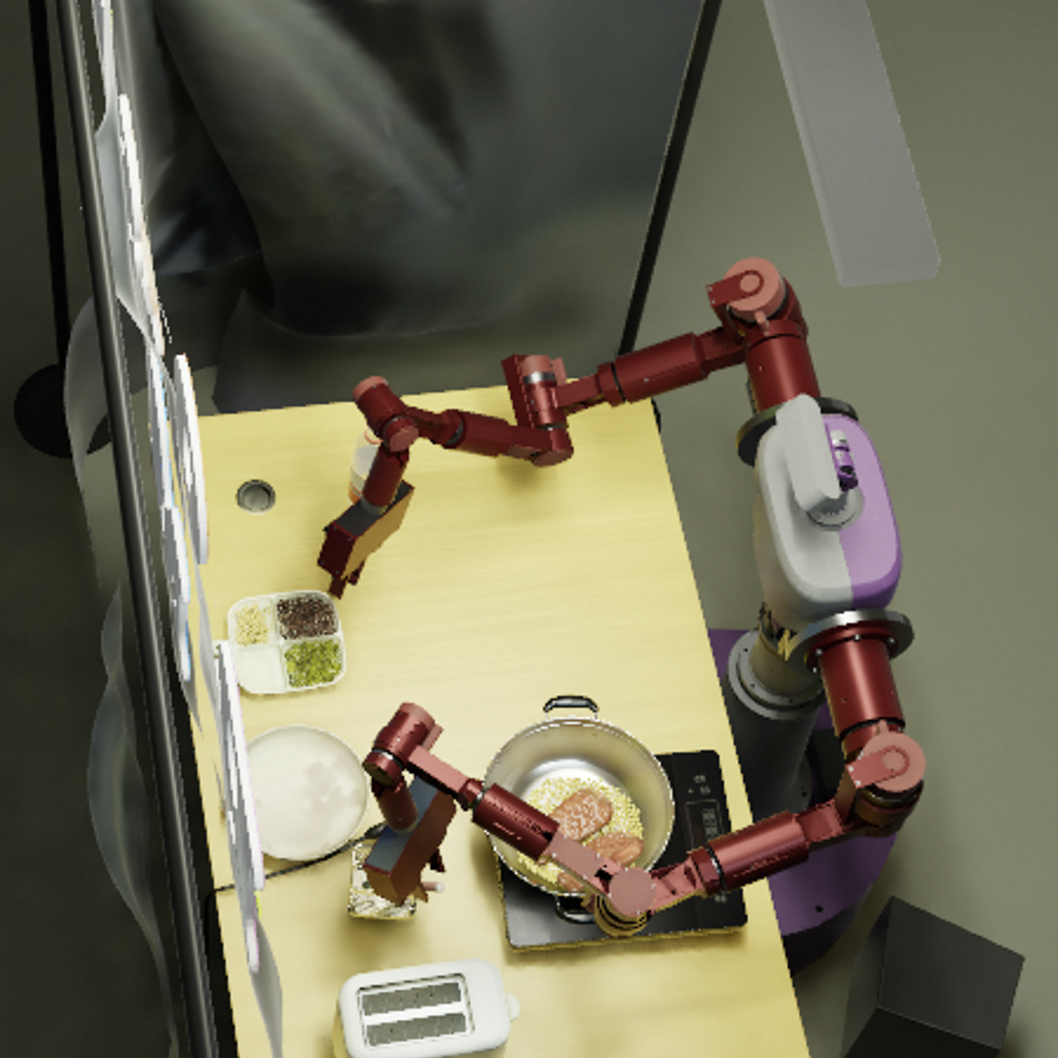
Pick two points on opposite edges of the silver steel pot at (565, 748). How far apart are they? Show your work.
True size ~ 25.4 cm
Opposite edges: (517, 732), (674, 814)
Apparent size = sqrt((674 - 517)**2 + (814 - 732)**2) = 177 px
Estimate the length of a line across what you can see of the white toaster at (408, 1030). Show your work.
True size ~ 25.5 cm
Opposite edges: (334, 1041), (519, 1014)
Apparent size = sqrt((519 - 334)**2 + (1041 - 1014)**2) = 187 px
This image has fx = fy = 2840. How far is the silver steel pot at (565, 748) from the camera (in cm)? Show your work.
Depth = focal length * true size / apparent size = 2840 * 25.4 / 177 = 407.5 cm
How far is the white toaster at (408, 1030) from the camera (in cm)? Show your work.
Depth = focal length * true size / apparent size = 2840 * 25.5 / 187 = 387.3 cm
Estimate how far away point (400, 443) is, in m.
3.915
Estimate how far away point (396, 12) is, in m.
4.015
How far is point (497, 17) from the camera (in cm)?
407.6
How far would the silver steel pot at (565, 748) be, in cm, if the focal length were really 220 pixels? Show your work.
Depth = focal length * true size / apparent size = 220 * 25.4 / 177 = 31.6 cm
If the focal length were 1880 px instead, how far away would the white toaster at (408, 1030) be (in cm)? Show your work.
Depth = focal length * true size / apparent size = 1880 * 25.5 / 187 = 256.4 cm
